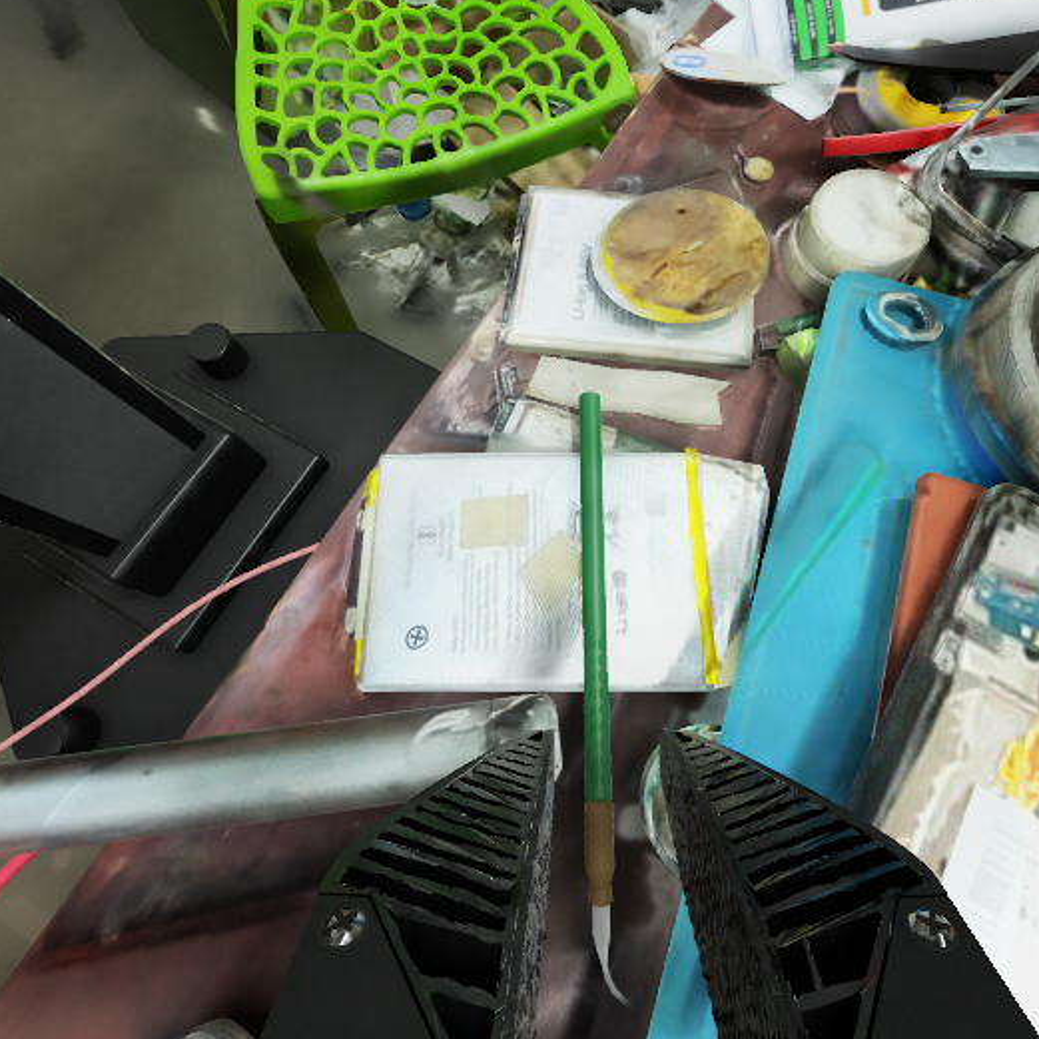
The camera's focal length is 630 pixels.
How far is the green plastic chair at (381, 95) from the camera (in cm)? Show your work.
Real size: about 41.7 cm
Endpoints: (239, 134), (612, 34)
Apparent size = sqrt((612 - 239)^2 + (134 - 34)^2) = 386 px
Distance = focal length * real size / apparent size = 630 * 41.7 / 386 = 68.1 cm
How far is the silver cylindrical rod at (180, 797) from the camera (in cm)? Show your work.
Real size: about 2.1 cm
Endpoints: (173, 739), (185, 831)
Apparent size = sqrt((185 - 173)^2 + (831 - 739)^2) = 93 px
Distance = focal length * real size / apparent size = 630 * 2.1 / 93 = 14.2 cm
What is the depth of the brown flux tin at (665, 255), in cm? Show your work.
Real size: about 5.7 cm
Endpoints: (592, 255), (769, 255)
Apparent size = 769 - 592 = 177 px
Distance = focal length * real size / apparent size = 630 * 5.7 / 177 = 20.3 cm
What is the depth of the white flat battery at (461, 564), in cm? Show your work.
Real size: about 6.7 cm
Endpoints: (459, 452), (464, 691)
Apparent size = sqrt((464 - 459)^2 + (691 - 452)^2) = 239 px
Distance = focal length * real size / apparent size = 630 * 6.7 / 239 = 17.7 cm
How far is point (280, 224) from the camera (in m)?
0.699
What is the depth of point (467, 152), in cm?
68.9
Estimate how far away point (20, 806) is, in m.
0.147
